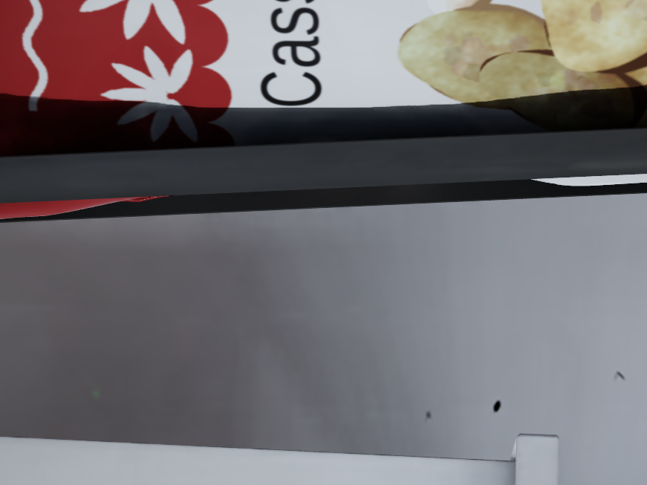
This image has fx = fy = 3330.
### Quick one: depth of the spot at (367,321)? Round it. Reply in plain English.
About 126 centimeters from the camera.

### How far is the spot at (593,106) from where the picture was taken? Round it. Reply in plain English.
Around 91 centimeters.

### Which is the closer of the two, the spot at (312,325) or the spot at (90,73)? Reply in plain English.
I'd say the spot at (90,73).

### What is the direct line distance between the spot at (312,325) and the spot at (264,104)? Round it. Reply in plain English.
Best guess: 37 centimeters.

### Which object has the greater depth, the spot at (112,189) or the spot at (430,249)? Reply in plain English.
The spot at (430,249), it's more distant.

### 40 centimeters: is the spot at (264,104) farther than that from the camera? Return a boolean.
True

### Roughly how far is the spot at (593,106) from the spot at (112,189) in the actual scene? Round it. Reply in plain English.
That's roughly 13 centimeters.

